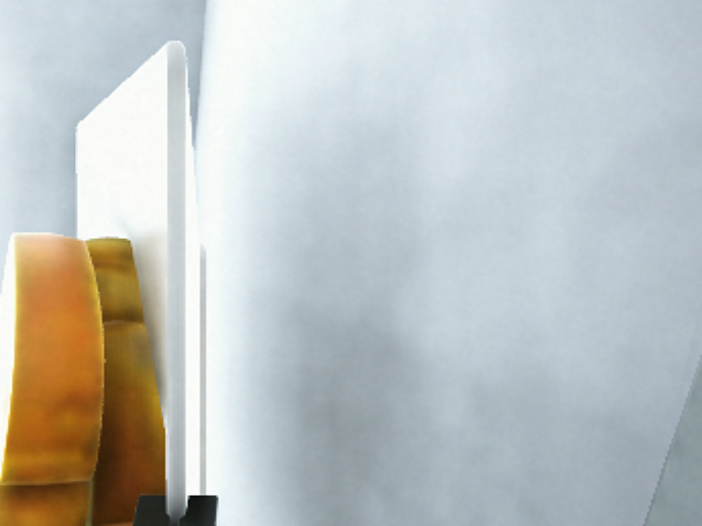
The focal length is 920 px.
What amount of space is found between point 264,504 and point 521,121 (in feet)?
0.617

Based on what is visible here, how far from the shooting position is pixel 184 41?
1.229 feet

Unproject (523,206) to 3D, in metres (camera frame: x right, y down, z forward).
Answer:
(0.028, -0.009, 0.155)

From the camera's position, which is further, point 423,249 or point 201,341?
point 201,341

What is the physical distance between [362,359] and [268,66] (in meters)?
0.113

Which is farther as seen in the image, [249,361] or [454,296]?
[249,361]

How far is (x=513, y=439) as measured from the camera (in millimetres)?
159

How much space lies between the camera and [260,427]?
0.305m

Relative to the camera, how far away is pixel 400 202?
0.199m

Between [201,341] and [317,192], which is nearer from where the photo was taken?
[201,341]

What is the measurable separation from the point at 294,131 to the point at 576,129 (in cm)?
13.5

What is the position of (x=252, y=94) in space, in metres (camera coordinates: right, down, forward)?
(-0.033, -0.057, 0.308)

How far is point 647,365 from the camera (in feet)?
0.418

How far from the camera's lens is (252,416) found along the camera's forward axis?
1.032 ft

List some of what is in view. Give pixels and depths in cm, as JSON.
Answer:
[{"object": "white plate", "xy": [152, 162], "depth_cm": 21.2}, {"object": "bread slice", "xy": [56, 337], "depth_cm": 20.1}]

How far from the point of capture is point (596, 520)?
13.8 cm

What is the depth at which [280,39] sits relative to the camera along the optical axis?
27.7 centimetres
